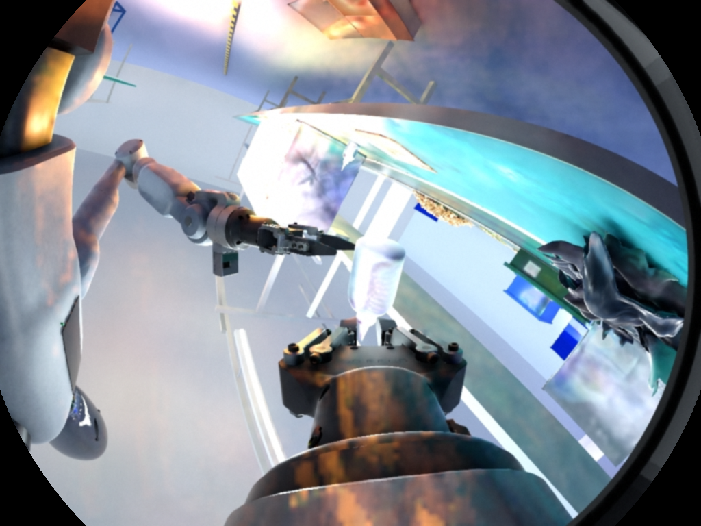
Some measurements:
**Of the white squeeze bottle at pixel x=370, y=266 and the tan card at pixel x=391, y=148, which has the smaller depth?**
The white squeeze bottle is closer.

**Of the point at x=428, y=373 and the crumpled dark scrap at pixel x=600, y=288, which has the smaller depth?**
The point at x=428, y=373 is closer.

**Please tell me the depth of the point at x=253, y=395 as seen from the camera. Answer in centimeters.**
94.2 cm.

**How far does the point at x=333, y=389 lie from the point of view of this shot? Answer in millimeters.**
Somewhere near 83 mm.

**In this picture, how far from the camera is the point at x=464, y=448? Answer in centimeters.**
That's 3.3 cm.

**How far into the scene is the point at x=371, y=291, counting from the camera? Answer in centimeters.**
The camera is 18.8 cm from the point at x=371, y=291.

